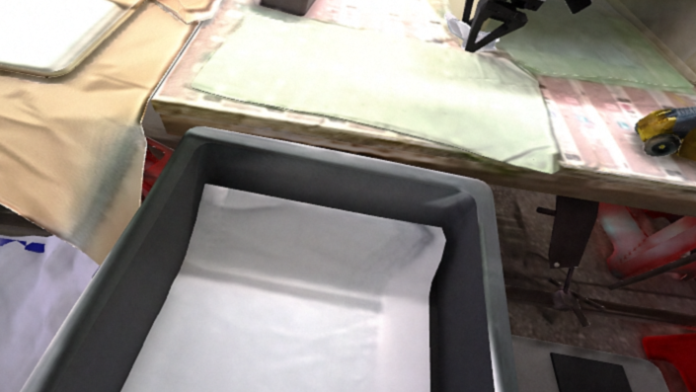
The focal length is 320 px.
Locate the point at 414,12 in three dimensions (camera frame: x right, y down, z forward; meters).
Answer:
(0.150, -0.435, 0.745)

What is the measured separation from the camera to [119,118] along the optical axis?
1.272 ft

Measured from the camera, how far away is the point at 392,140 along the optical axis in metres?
0.493

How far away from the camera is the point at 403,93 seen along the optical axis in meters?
0.558

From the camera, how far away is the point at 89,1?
539mm

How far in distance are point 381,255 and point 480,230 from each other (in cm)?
9.8

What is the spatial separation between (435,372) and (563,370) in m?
0.800

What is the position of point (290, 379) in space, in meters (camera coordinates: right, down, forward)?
(-0.052, 0.158, 0.277)

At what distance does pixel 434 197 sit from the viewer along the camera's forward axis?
1.092 feet

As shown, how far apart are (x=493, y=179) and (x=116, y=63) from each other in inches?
25.36

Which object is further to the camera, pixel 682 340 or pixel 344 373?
pixel 682 340

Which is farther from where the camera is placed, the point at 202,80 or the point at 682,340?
the point at 682,340

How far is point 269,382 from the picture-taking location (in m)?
0.273

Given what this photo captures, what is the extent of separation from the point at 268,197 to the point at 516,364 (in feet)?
2.841

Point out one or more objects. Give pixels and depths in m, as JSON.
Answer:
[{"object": "white tray", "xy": [0, 5], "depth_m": 0.492}]

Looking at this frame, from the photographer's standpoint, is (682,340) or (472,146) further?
(682,340)

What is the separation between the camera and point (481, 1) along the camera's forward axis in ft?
1.334

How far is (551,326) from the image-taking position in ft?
3.824
